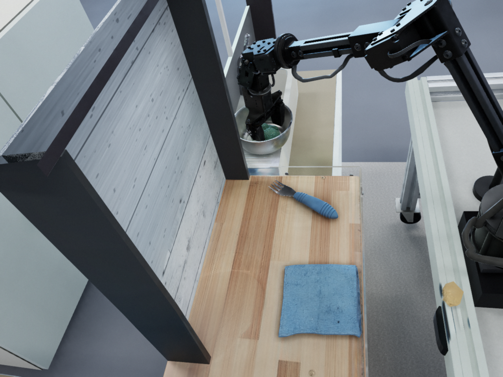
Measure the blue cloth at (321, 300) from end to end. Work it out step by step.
Actual span ≈ 11.0 cm
Opposite edges: (282, 300), (359, 301)
Apparent span = √((359 − 282)² + (301 − 300)²) = 77 px
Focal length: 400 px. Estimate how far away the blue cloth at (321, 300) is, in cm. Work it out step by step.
Depth = focal length × actual span ÷ apparent span = 400 × 11.0 ÷ 77 = 57.1 cm
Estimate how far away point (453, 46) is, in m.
0.412
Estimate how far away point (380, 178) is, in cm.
136.8
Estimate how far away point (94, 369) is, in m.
1.109
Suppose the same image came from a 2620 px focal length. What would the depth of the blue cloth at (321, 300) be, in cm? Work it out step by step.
Depth = focal length × actual span ÷ apparent span = 2620 × 11.0 ÷ 77 = 374.3 cm
